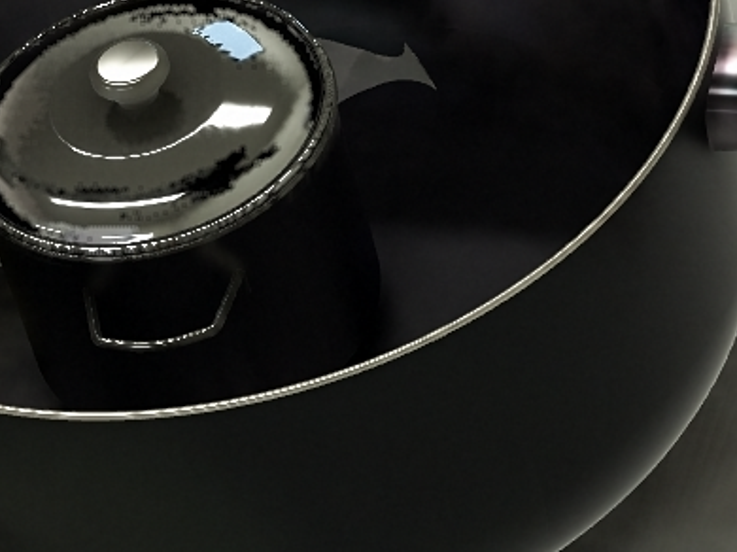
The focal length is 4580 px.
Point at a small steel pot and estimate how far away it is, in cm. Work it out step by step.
Location: (239, 297)
Edge pixels: (24, 328), (360, 194)
Size in the image = √((360 − 24)² + (328 − 194)²) = 362 px
Physical size ≈ 8.9 cm
Depth = focal length × physical size / size in the image = 4580 × 8.9 / 362 = 112.6 cm
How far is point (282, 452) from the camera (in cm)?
100.4
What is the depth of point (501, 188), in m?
1.175
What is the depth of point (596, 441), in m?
1.043
